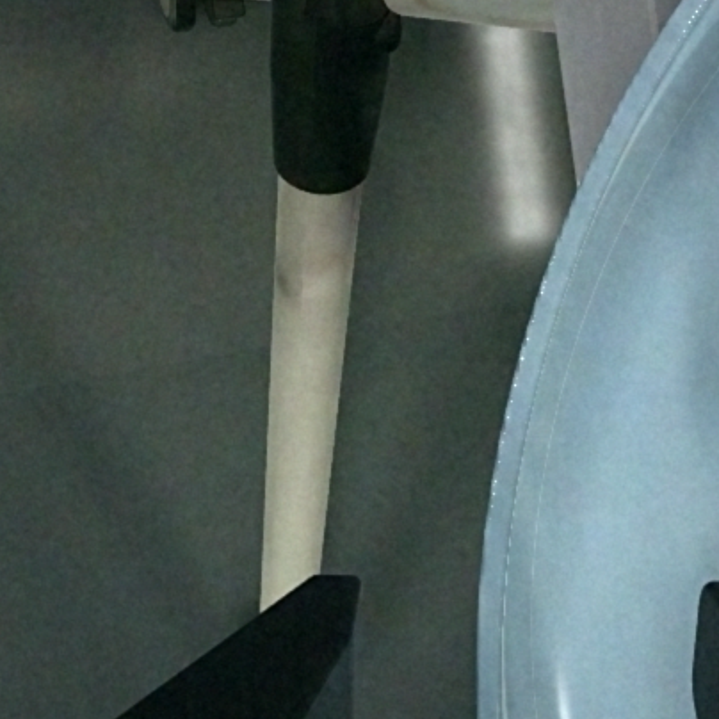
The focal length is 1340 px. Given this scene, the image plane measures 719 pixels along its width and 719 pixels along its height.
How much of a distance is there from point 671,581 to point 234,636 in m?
0.057

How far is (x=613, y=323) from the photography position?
5.04 inches

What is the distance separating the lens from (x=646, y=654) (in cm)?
13.1

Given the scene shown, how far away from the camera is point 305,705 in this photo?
0.259ft

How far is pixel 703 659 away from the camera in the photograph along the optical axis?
10.4 centimetres

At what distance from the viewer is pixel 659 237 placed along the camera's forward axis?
0.423 ft

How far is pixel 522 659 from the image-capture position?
0.126 m

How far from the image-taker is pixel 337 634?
9.1 centimetres

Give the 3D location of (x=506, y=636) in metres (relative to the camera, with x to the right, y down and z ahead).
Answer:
(0.014, 0.026, 0.123)

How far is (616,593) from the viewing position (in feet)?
0.425

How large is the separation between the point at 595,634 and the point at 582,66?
0.213 feet

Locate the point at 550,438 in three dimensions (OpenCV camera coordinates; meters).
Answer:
(0.018, 0.008, 0.126)

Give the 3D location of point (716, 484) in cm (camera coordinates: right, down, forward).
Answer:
(3.6, 1.3, 13.2)

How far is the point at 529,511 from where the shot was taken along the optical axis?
0.125 meters
